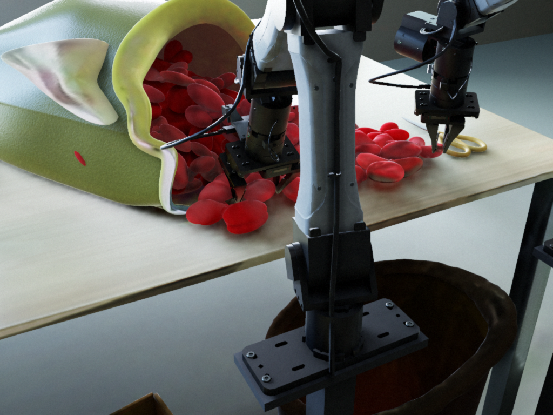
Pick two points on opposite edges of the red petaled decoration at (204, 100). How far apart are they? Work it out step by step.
Real size ~ 7.4 cm
Opposite edges: (203, 127), (206, 86)
Apparent size = sqrt((206 - 203)**2 + (127 - 86)**2) = 41 px
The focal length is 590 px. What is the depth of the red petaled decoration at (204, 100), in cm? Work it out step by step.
Distance from the camera = focal length * real size / apparent size = 590 * 7.4 / 41 = 106.5 cm
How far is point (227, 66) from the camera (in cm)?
124.6
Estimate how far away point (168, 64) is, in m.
1.17
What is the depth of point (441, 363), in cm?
118.4
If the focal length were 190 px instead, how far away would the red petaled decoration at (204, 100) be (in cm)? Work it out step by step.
Distance from the camera = focal length * real size / apparent size = 190 * 7.4 / 41 = 34.3 cm
